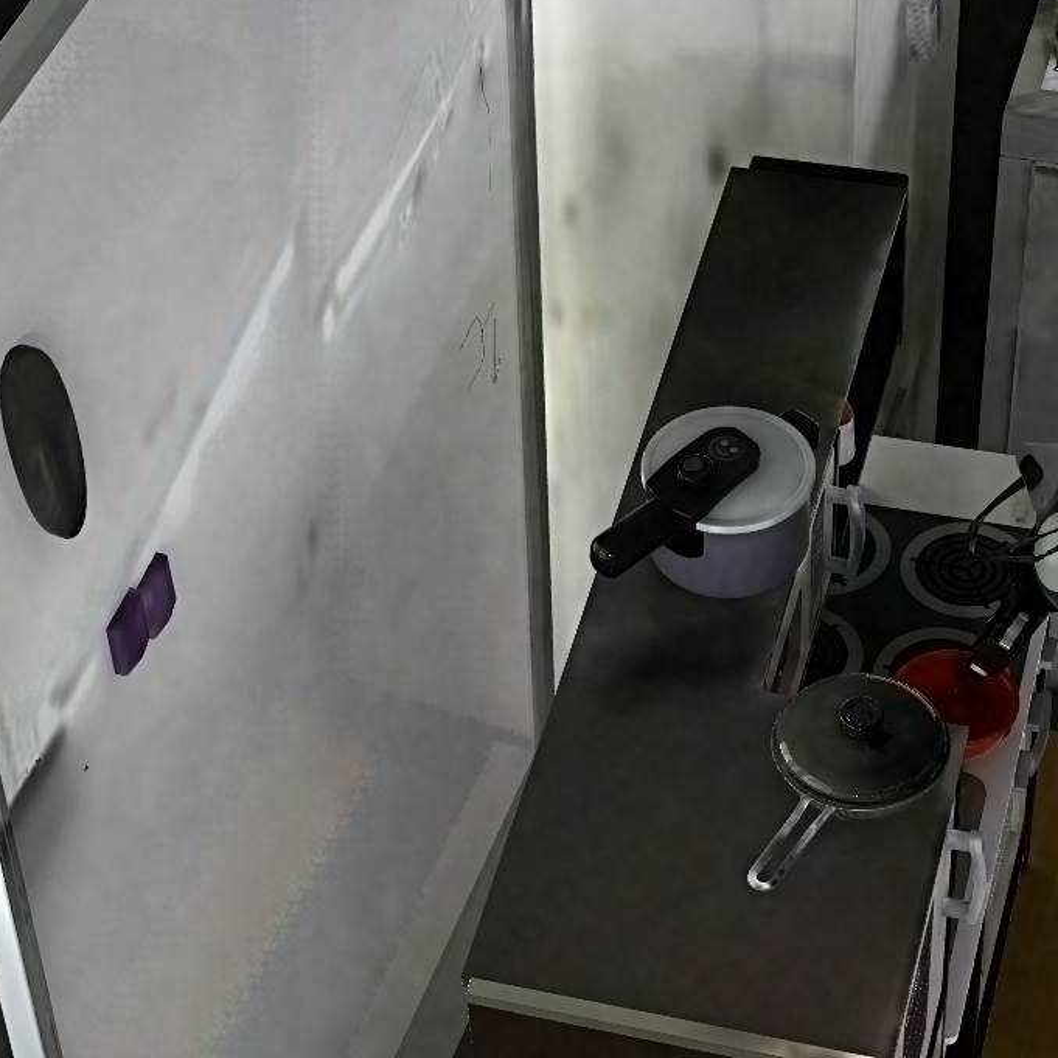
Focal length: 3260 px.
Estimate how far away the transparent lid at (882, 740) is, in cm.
224.8
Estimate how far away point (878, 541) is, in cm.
295.7
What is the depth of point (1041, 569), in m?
2.491
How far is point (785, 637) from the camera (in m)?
2.452
